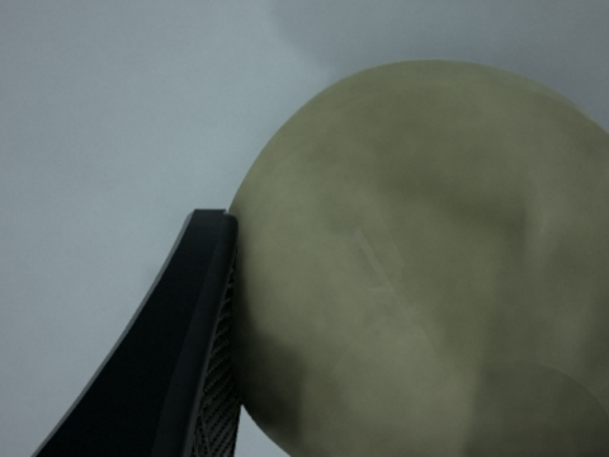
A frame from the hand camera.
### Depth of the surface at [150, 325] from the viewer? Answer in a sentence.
The depth is 7.5 cm.

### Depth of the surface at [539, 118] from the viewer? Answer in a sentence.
The depth is 8.0 cm.

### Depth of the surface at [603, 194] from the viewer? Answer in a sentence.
The depth is 7.8 cm.

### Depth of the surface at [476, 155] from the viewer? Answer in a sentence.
The depth is 7.6 cm.

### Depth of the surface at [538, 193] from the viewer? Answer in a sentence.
The depth is 7.5 cm.

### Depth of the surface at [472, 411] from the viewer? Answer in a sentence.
The depth is 6.7 cm.

